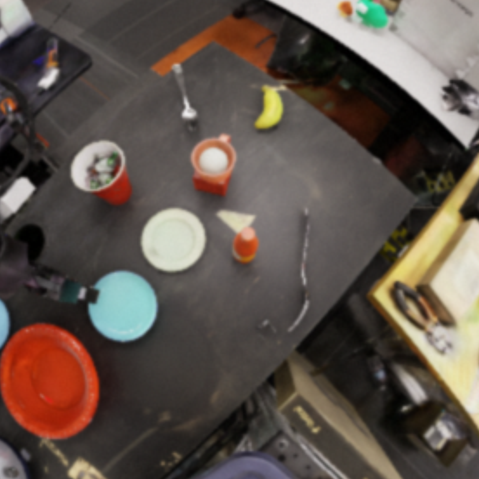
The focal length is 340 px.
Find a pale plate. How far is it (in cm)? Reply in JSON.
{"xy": [186, 242], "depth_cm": 50.0}
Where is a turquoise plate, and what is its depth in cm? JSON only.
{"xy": [125, 294], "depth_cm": 47.2}
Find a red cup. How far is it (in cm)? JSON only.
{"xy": [98, 150], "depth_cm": 43.5}
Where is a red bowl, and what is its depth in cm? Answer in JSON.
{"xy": [32, 375], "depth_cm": 48.1}
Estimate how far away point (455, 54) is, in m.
0.561
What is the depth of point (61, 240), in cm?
51.0
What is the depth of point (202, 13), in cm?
141.8
